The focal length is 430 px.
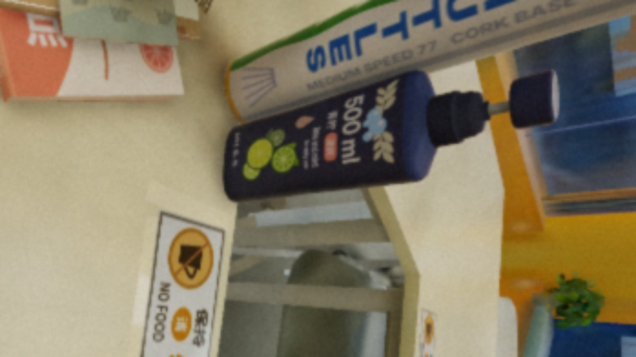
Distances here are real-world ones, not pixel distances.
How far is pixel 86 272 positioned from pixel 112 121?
4.70 inches

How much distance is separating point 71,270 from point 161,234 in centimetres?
9.0

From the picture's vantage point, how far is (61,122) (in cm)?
27.3

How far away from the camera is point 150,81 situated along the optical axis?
331mm

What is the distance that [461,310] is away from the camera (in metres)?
1.087

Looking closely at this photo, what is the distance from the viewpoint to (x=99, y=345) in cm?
27.1

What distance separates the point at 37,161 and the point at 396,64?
270 mm

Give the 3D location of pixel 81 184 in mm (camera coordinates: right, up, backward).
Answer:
(-171, 0, -280)

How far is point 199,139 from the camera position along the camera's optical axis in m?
0.399

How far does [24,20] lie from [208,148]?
0.193 m

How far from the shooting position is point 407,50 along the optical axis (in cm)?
36.9

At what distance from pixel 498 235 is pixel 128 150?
1260mm

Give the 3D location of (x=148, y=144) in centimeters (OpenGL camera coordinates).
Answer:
(-14.2, 3.1, -34.3)

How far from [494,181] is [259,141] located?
3.639 feet

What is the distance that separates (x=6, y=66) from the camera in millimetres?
233

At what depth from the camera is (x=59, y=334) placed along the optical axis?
244mm

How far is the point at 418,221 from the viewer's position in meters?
0.884

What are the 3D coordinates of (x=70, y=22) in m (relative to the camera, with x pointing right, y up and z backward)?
(-0.162, 0.104, -0.266)
